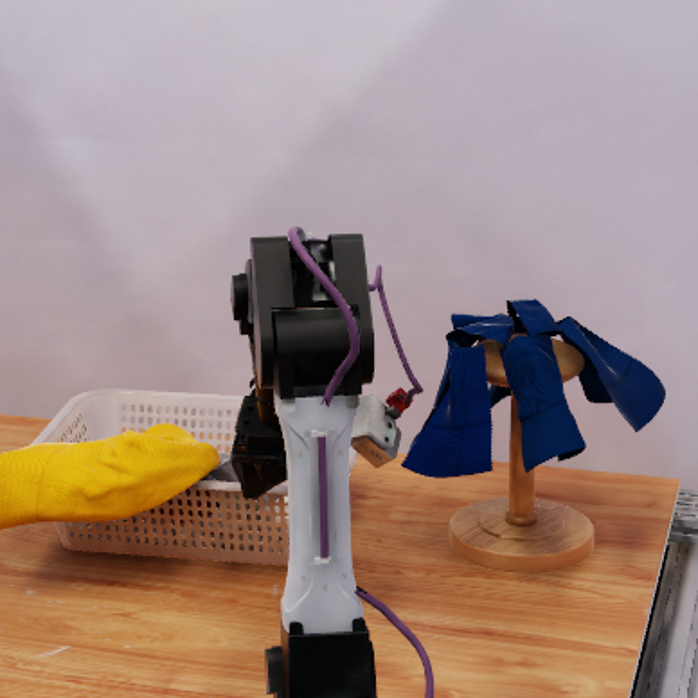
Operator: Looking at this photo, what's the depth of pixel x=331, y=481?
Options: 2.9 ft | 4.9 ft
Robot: 4.9 ft
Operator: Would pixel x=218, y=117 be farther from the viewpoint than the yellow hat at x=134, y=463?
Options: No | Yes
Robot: Yes
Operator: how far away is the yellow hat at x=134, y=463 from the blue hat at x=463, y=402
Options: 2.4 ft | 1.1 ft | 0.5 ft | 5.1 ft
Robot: 1.1 ft
